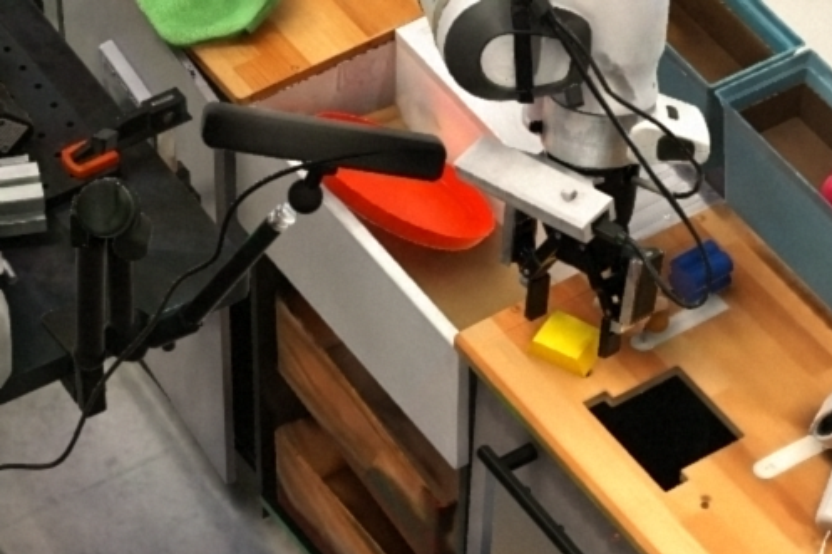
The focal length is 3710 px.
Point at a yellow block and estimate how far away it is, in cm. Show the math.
Location: (573, 335)
Edges: (556, 366), (578, 319)
Apparent size = sqrt((578 - 556)^2 + (366 - 319)^2) = 52 px
True size ≈ 4.3 cm
Distance from the camera = focal length * true size / apparent size = 3710 * 4.3 / 52 = 306.8 cm
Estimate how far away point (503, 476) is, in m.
3.010
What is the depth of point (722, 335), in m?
3.038
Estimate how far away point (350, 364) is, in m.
3.468
